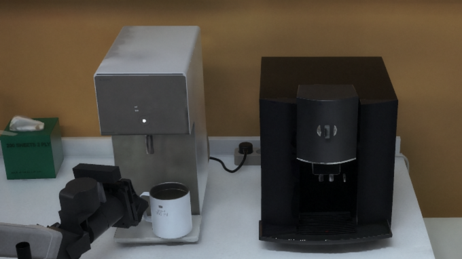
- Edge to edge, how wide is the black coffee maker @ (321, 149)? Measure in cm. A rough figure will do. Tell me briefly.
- I'd say 28 cm.
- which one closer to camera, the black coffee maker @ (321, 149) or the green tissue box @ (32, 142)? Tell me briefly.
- The black coffee maker is closest.
